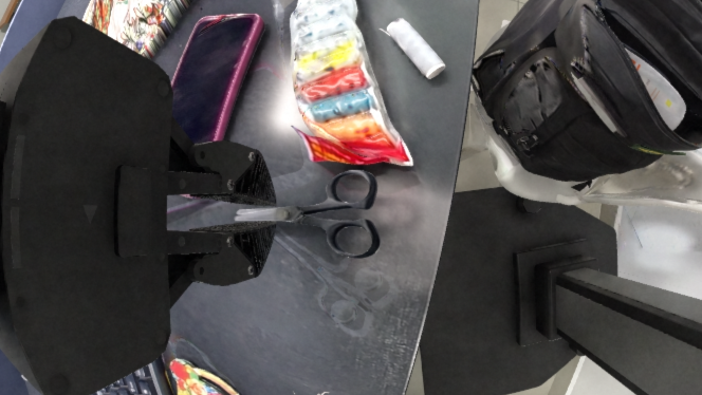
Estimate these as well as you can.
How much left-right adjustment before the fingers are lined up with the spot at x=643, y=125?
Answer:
13 in right
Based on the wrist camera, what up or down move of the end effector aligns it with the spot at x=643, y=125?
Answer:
3 in up
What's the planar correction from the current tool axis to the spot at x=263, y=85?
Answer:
1 in left and 4 in up
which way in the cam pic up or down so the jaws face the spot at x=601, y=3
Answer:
Up
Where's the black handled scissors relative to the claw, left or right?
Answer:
Right
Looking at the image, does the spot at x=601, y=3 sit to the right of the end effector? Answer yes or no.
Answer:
Yes
